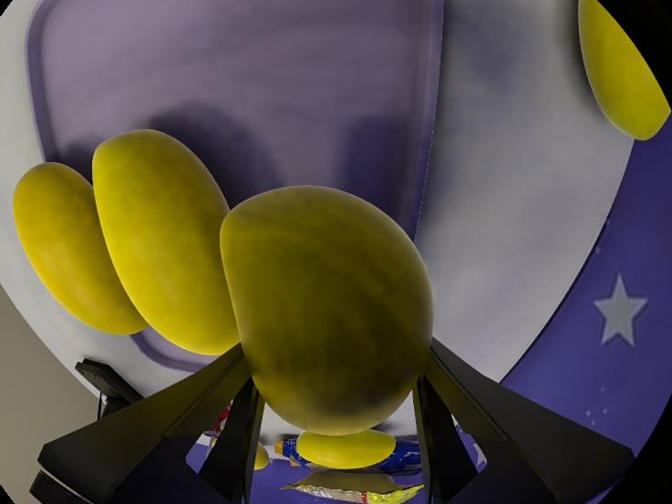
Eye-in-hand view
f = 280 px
farther one between the food bag at [334, 488] and the yellow mango at [337, 269] = The food bag.
the surface at [274, 58] range from camera = 0.09 metres.
depth order the surface at [309, 478] vs the surface at [469, 99] - farther = The surface at [309, 478].
camera-to-surface at [96, 231] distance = 0.10 metres.
the surface at [567, 290] depth value = 0.16 metres.
